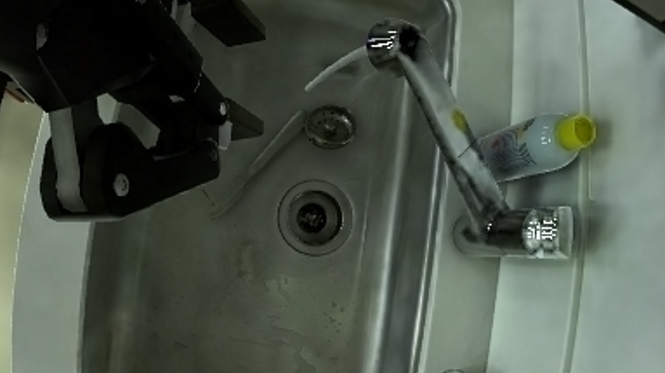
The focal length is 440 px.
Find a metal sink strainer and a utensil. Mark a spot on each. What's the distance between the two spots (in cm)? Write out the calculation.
Metal sink strainer: pixel (337, 132), depth ≈ 66.4 cm
Utensil: pixel (230, 198), depth ≈ 61.2 cm
Gap in the image plane ≈ 18.3 cm
Depth gap = 66.4 - 61.2 = 5.2 cm
Distance = √(gap in the image plane² + depth gap²) = √(18.3² + 5.2²) = 19.0 cm
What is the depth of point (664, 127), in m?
0.358
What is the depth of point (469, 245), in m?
0.516
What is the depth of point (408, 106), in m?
0.707
